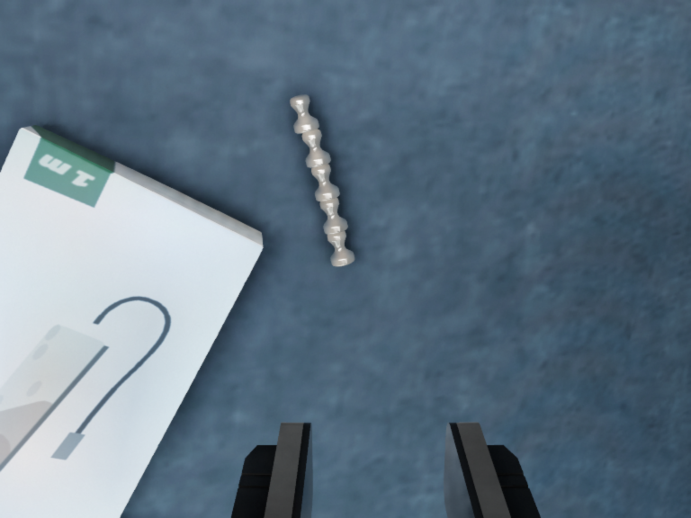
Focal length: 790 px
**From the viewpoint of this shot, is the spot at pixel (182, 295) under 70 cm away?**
yes

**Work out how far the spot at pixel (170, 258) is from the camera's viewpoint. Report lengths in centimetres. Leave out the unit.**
33.9

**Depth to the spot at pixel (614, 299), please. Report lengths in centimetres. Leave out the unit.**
39.8

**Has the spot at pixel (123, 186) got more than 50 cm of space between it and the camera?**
no

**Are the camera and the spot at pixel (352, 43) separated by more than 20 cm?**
yes

